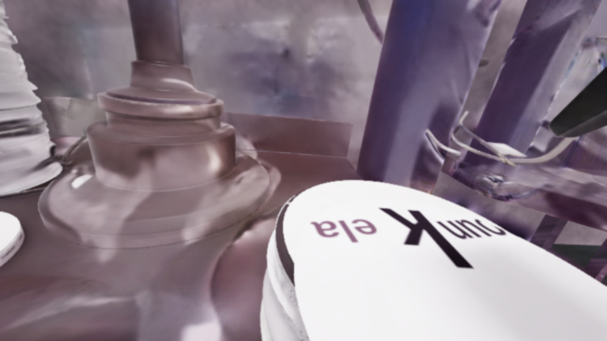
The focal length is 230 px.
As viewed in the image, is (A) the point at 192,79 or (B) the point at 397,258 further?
(A) the point at 192,79

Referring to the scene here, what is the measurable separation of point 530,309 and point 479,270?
1.9 centimetres

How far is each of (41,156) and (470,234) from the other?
18.03 inches

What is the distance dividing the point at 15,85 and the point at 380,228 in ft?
1.344

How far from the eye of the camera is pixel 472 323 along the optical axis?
0.076 meters

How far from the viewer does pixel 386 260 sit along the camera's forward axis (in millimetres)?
99

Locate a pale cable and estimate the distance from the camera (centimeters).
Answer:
[518,162], 28.4 centimeters

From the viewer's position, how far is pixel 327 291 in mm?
81

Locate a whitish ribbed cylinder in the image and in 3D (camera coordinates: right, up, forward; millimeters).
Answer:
(14,159), at (-334, 13, 261)

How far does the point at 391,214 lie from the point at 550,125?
0.283 ft

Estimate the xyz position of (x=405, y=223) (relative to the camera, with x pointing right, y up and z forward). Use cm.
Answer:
(5.8, -3.0, 12.9)

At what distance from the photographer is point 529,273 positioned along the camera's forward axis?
101 millimetres

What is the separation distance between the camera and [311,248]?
10.1 centimetres

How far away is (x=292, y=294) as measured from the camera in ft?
0.325

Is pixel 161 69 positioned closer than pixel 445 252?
No

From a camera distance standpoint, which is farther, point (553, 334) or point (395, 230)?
point (395, 230)

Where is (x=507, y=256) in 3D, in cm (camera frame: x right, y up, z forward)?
(10.1, -4.2, 11.1)

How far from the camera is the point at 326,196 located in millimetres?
155

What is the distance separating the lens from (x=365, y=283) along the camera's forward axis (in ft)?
0.282
